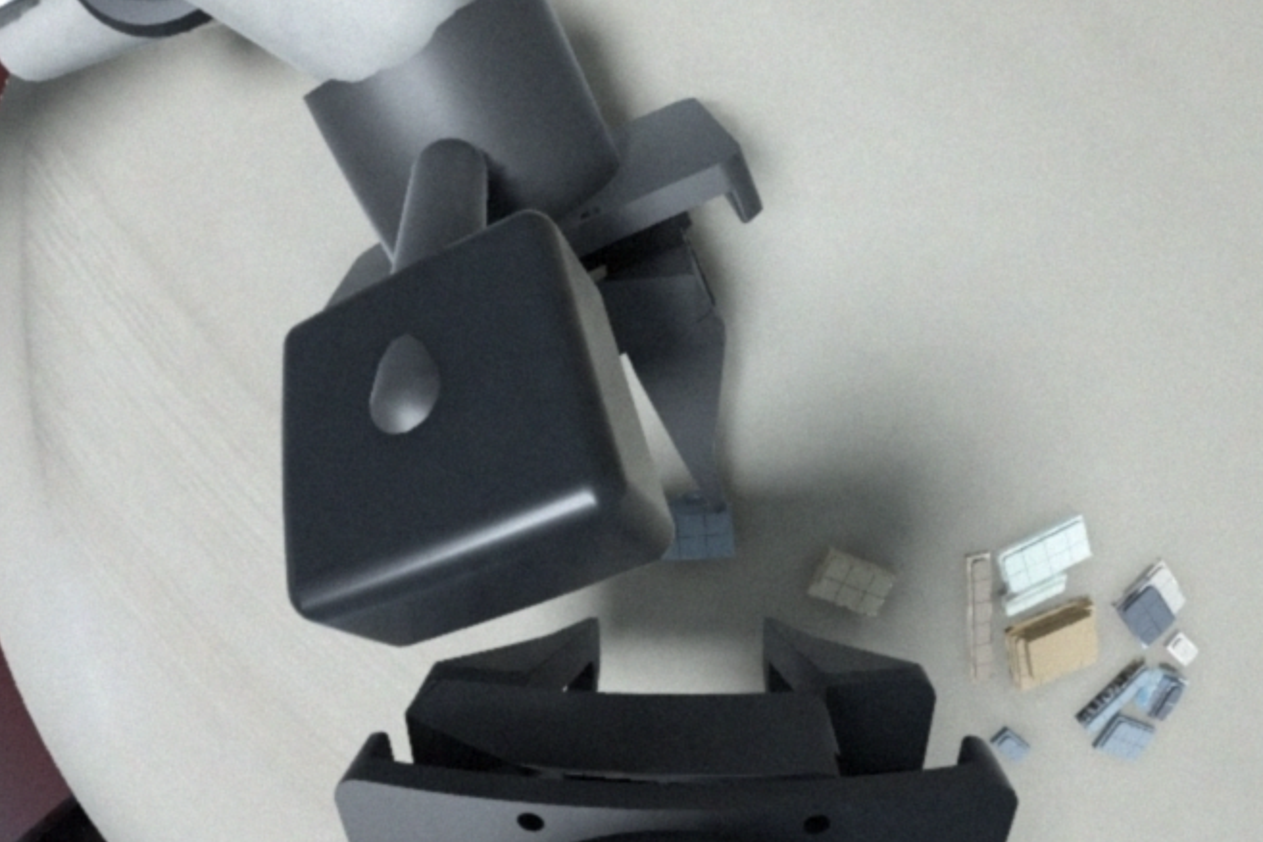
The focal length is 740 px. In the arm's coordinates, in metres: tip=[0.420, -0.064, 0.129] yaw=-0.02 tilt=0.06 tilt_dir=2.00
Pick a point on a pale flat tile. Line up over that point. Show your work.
Pale flat tile: pixel (1033, 568)
Spot straight below the gripper: (684, 596)
Offset right in the image ≈ 0.111 m
Offset up in the image ≈ 0.007 m
Image right, in the arm's axes = (cos(yaw), sin(yaw)) = (cos(-0.02), sin(-0.02)) = (1.000, -0.020)
Image up, in the arm's axes = (-sin(yaw), cos(yaw)) = (0.020, 1.000)
Move = offset right * image right + offset up * image up = 0.111 * (1.000, -0.020) + 0.007 * (0.020, 1.000) = (0.111, 0.005) m
New position = tip + move = (0.420, -0.064) + (0.111, 0.005) = (0.531, -0.059) m
Length of the move = sqrt(0.111^2 + 0.005^2) = 0.111 m
Lined up to begin with (within 0.02 m)? 0.111 >= 0.02, so no
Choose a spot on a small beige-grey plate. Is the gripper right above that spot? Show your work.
Small beige-grey plate: pixel (837, 583)
Spot straight below the gripper: (684, 596)
Offset right in the image ≈ 0.046 m
Offset up in the image ≈ 0.007 m
Image right, in the arm's axes = (cos(yaw), sin(yaw)) = (cos(-0.02), sin(-0.02)) = (1.000, -0.020)
Image up, in the arm's axes = (-sin(yaw), cos(yaw)) = (0.020, 1.000)
Move = offset right * image right + offset up * image up = 0.046 * (1.000, -0.020) + 0.007 * (0.020, 1.000) = (0.046, 0.006) m
New position = tip + move = (0.420, -0.064) + (0.046, 0.006) = (0.466, -0.058) m
Length of the move = sqrt(0.046^2 + 0.006^2) = 0.046 m
Lined up (within 0.02 m)? 0.046 >= 0.02, so no
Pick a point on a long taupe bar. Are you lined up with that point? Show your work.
Long taupe bar: pixel (977, 610)
Spot straight below the gripper: (684, 596)
Offset right in the image ≈ 0.093 m
Offset up in the image ≈ -0.006 m
Image right, in the arm's axes = (cos(yaw), sin(yaw)) = (cos(-0.02), sin(-0.02)) = (1.000, -0.020)
Image up, in the arm's axes = (-sin(yaw), cos(yaw)) = (0.020, 1.000)
Move = offset right * image right + offset up * image up = 0.093 * (1.000, -0.020) + (-0.006) * (0.020, 1.000) = (0.093, -0.008) m
New position = tip + move = (0.420, -0.064) + (0.093, -0.008) = (0.513, -0.072) m
Length of the move = sqrt(0.093^2 + (-0.008)^2) = 0.093 m
Lined up (within 0.02 m)? 0.093 >= 0.02, so no
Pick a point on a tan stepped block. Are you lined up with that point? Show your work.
Tan stepped block: pixel (1056, 644)
Spot straight below the gripper: (684, 596)
Offset right in the image ≈ 0.120 m
Offset up in the image ≈ -0.018 m
Image right, in the arm's axes = (cos(yaw), sin(yaw)) = (cos(-0.02), sin(-0.02)) = (1.000, -0.020)
Image up, in the arm's axes = (-sin(yaw), cos(yaw)) = (0.020, 1.000)
Move = offset right * image right + offset up * image up = 0.120 * (1.000, -0.020) + (-0.018) * (0.020, 1.000) = (0.120, -0.020) m
New position = tip + move = (0.420, -0.064) + (0.120, -0.020) = (0.540, -0.084) m
Length of the move = sqrt(0.120^2 + (-0.020)^2) = 0.122 m
Lined up (within 0.02 m)? 0.122 >= 0.02, so no
